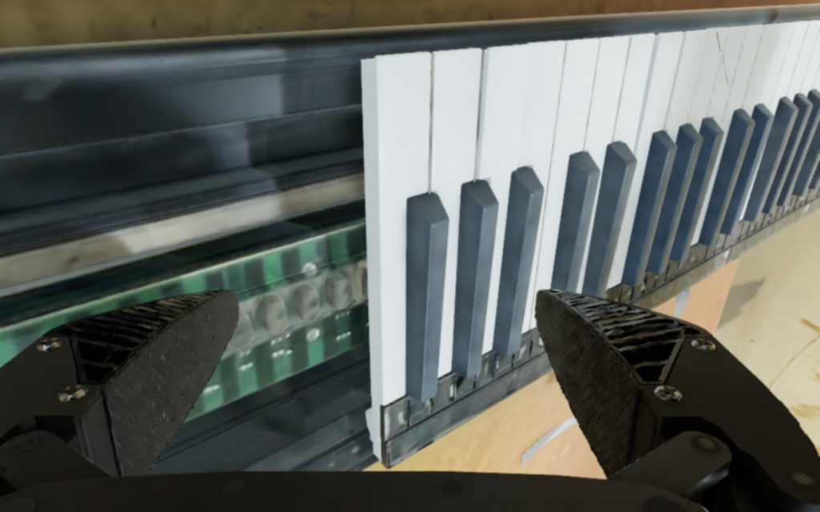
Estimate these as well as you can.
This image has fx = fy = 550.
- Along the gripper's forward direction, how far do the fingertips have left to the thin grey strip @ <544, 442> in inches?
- About 9.5 inches along the axis.
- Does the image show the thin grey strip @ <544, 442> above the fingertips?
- No.
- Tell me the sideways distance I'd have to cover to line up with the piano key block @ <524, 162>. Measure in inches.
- Something like 2.2 inches to the right.
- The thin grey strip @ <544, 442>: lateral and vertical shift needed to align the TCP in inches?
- Correction is 5.1 inches to the right and 10.0 inches down.
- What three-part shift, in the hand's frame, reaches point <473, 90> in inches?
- The move is 1.2 inches to the right, 2.5 inches up and 1.3 inches forward.
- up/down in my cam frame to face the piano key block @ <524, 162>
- Move the hand up.
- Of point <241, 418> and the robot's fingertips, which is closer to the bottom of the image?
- Point <241, 418> is nearer the bottom of the image than the robot's fingertips.
